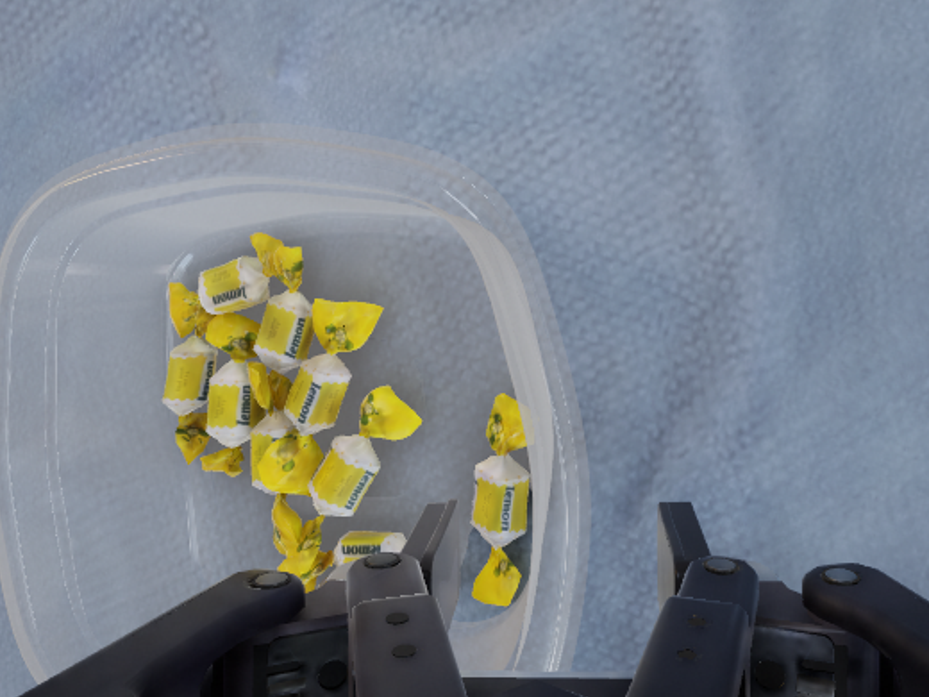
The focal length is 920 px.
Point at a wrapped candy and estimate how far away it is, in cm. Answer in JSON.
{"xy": [502, 508], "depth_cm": 26.0}
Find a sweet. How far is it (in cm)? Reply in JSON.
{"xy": [231, 283], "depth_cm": 28.2}
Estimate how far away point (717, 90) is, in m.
0.25
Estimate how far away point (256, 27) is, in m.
0.30
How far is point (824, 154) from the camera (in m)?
0.24
